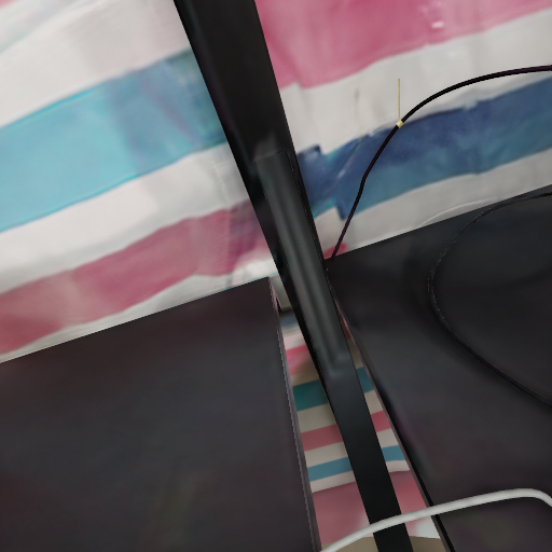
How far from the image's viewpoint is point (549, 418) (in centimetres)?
17.9

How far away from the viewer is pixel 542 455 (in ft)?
0.549

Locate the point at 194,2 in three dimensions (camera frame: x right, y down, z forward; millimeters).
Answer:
(-56, -189, 212)

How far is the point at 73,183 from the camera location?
0.277 meters

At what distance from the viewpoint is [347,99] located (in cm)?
28.5

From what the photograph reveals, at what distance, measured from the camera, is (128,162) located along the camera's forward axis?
0.273 meters

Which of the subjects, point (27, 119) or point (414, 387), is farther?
point (27, 119)

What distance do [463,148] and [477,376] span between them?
243 mm

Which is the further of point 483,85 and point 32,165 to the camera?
point 483,85

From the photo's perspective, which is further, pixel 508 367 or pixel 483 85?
pixel 483 85

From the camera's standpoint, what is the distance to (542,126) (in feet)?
1.081

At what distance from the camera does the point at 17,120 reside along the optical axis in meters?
0.242

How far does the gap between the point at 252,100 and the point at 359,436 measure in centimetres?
30.2

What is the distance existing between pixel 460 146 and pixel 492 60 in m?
0.075

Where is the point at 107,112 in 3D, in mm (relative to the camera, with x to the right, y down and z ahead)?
(-137, -132, 248)

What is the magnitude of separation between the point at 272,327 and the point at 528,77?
35.1 cm

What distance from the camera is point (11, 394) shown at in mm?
351

